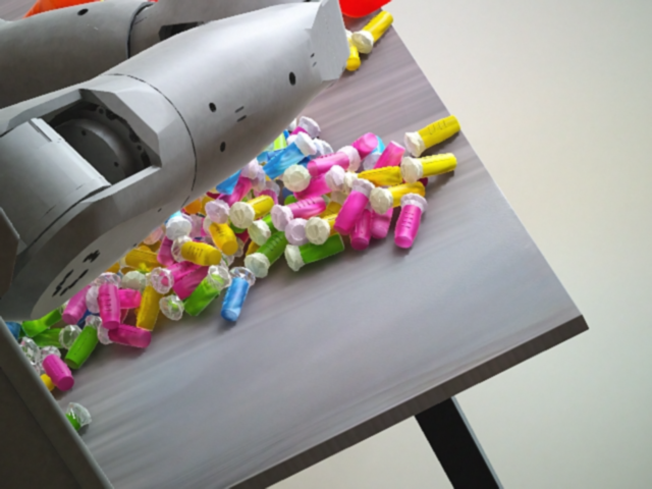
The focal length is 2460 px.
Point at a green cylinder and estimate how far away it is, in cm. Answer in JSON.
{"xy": [296, 255], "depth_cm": 233.6}
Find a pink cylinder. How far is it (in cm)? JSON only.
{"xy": [108, 335], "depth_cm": 237.1}
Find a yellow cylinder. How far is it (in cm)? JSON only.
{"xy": [255, 208], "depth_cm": 236.9}
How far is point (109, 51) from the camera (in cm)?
205.0
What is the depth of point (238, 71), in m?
1.816
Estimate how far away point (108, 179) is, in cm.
171.9
